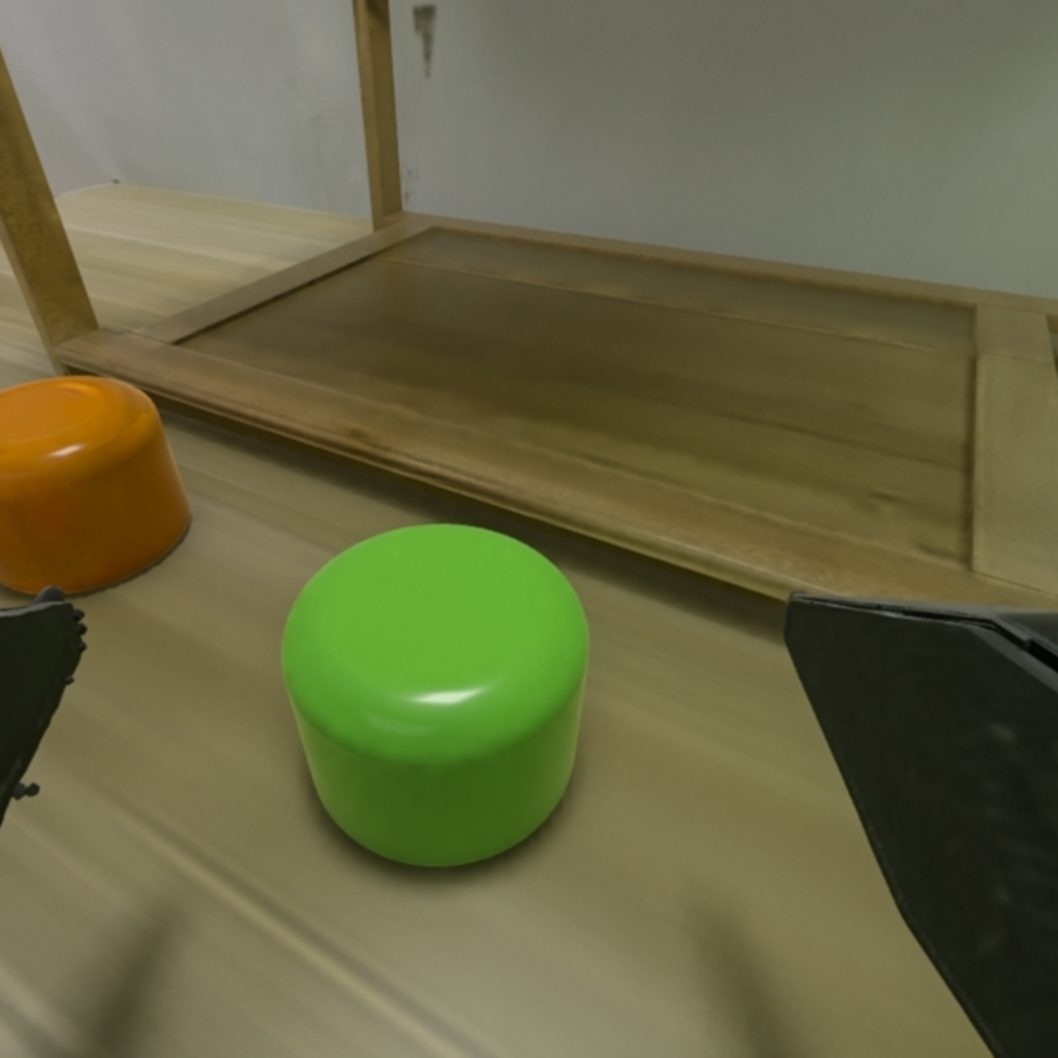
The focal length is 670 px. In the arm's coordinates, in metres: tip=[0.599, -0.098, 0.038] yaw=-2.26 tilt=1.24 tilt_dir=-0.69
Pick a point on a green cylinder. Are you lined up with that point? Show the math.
Green cylinder: at (472, 832)
Going straight down, the gripper lands at: (434, 741)
Gap right in the image: about 0.006 m
Gap up in the image: about -0.001 m
Image right, in the arm's axes = (cos(yaw), sin(yaw)) = (cos(-2.26), sin(-2.26)) = (-0.636, -0.772)
Image up, in the arm's axes = (-sin(yaw), cos(yaw)) = (0.772, -0.636)
Move = gap right * image right + gap up * image up = 0.006 * (-0.636, -0.772) + (-0.001) * (0.772, -0.636) = (-0.005, -0.004) m
Goal = tip + move = (0.599, -0.098) + (-0.005, -0.004) = (0.594, -0.102) m
Distance to move = sqrt((-0.005)^2 + (-0.004)^2) = 0.006 m
Lined up (within 0.02 m)? 0.006 < 0.02, so yes
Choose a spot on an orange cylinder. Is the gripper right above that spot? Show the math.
Orange cylinder: at (29, 549)
Going straight down, the gripper lands at: (434, 741)
Gap right in the image: about -0.099 m
Gap up in the image: about 0.066 m
Image right, in the arm's axes = (cos(yaw), sin(yaw)) = (cos(-2.26), sin(-2.26)) = (-0.636, -0.772)
Image up, in the arm's axes = (-sin(yaw), cos(yaw)) = (0.772, -0.636)
Move = gap right * image right + gap up * image up = -0.099 * (-0.636, -0.772) + 0.066 * (0.772, -0.636) = (0.114, 0.034) m
Goal = tip + move = (0.599, -0.098) + (0.114, 0.034) = (0.713, -0.064) m
Distance to move = sqrt(0.114^2 + 0.034^2) = 0.119 m
Lined up (within 0.02 m)? 0.119 >= 0.02, so no
